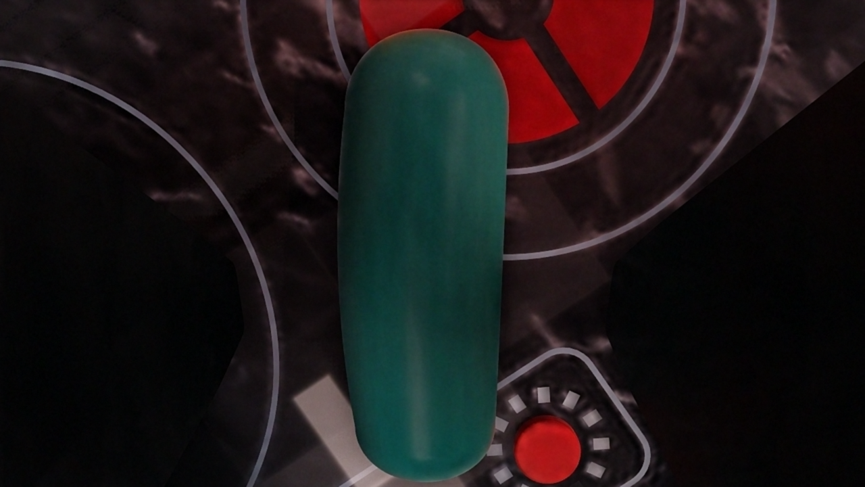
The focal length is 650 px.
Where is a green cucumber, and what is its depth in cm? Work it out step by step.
Pixel: (424, 181)
Edge pixels: (409, 480), (428, 28)
Span in pixels = sqrt((428 - 409)**2 + (480 - 28)**2) = 452 px
Real span ~ 6.5 cm
Distance from the camera = focal length * real span / span in pixels = 650 * 6.5 / 452 = 9.3 cm
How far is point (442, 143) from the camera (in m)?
0.089
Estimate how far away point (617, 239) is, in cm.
11.5
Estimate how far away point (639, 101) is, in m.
0.113
